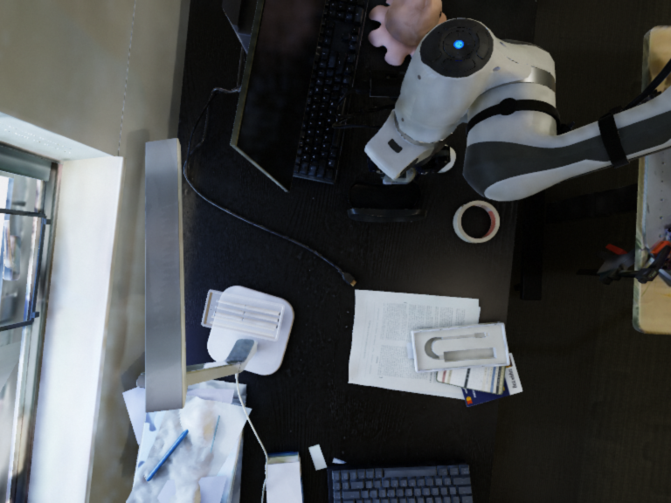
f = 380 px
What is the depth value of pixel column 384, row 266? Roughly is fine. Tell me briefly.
87 centimeters from the camera.
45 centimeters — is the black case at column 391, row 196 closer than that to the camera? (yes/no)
No.
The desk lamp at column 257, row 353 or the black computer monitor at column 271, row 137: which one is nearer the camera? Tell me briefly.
The black computer monitor.
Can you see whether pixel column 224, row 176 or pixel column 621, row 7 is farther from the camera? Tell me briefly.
Pixel column 621, row 7 lies farther out.
